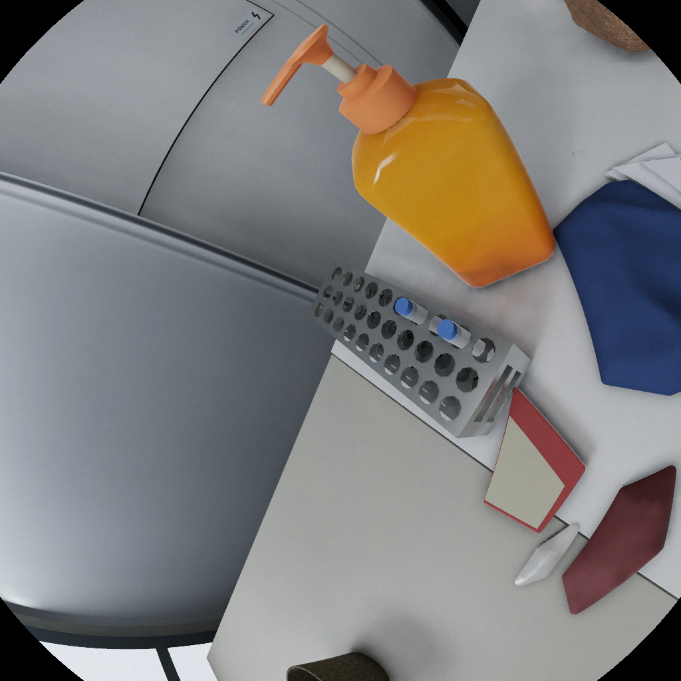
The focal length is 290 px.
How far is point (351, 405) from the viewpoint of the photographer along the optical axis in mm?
421

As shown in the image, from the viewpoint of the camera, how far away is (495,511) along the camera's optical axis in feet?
0.761

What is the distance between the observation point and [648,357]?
0.459 ft

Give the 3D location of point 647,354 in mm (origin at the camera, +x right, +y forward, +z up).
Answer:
(242, 141, -11)

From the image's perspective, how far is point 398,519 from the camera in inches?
12.24

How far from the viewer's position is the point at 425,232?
217 mm

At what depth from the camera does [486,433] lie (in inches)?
10.01

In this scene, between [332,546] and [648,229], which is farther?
[332,546]

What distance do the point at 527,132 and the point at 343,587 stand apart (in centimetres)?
70.8

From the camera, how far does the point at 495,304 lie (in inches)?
11.35

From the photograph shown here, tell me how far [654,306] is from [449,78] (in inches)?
9.19

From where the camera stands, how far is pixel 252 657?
432 millimetres

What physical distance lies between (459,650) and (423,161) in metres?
0.480

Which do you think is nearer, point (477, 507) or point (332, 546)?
point (477, 507)

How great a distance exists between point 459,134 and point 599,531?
0.322 metres

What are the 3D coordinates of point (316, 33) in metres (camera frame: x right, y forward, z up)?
(-0.012, 0.093, 0.161)

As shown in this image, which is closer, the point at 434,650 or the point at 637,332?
the point at 637,332
